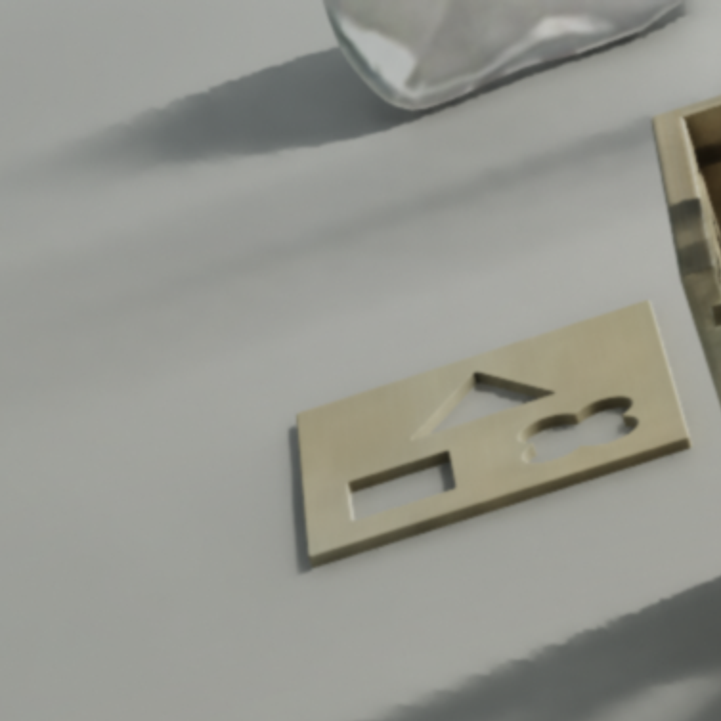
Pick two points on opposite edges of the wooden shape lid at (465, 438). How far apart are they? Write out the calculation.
Real span ≈ 12.7 cm
Opposite edges: (302, 490), (671, 373)
Span in the image = √((671 - 302)² + (490 - 373)²) = 387 px
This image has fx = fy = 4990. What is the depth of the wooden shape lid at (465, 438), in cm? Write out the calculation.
Distance from the camera = focal length · real span / span in the image = 4990 · 12.7 / 387 = 163.8 cm
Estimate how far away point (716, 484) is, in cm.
154.7
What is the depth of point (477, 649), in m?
1.495
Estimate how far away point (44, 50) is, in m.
2.250
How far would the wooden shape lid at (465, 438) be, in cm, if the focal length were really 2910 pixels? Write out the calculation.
Distance from the camera = focal length · real span / span in the image = 2910 · 12.7 / 387 = 95.5 cm
